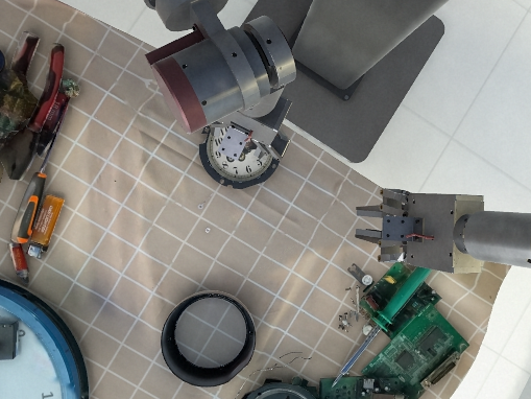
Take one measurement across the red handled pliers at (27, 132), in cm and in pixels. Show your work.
Physical size ≈ 18.8 cm
Opposite edges: (7, 174), (64, 55)
Size in the image = √((64 − 7)² + (174 − 55)²) = 132 px
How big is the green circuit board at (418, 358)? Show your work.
Physical size ≈ 13.3 cm
Opposite edges: (391, 386), (451, 325)
Size in the image = √((451 − 391)² + (386 − 325)²) = 86 px
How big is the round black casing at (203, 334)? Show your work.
Physical size ≈ 13.5 cm
Opposite edges: (175, 306), (240, 371)
Size in the image = √((240 − 175)² + (371 − 306)²) = 92 px
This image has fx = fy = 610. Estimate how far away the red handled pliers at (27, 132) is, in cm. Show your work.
Distance = focal length × physical size ÷ size in the image = 610 × 18.8 ÷ 132 = 86.9 cm
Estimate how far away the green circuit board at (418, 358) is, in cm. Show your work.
Distance = focal length × physical size ÷ size in the image = 610 × 13.3 ÷ 86 = 94.3 cm
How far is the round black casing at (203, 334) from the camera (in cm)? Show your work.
Distance = focal length × physical size ÷ size in the image = 610 × 13.5 ÷ 92 = 89.5 cm
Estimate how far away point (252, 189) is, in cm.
93.0
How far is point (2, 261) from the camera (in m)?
0.875
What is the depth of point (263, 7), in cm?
143.5
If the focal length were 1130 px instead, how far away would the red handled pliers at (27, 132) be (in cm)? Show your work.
Distance = focal length × physical size ÷ size in the image = 1130 × 18.8 ÷ 132 = 160.9 cm
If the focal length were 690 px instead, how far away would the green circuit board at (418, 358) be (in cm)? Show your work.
Distance = focal length × physical size ÷ size in the image = 690 × 13.3 ÷ 86 = 106.7 cm
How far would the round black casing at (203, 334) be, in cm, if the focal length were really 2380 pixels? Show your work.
Distance = focal length × physical size ÷ size in the image = 2380 × 13.5 ÷ 92 = 349.2 cm
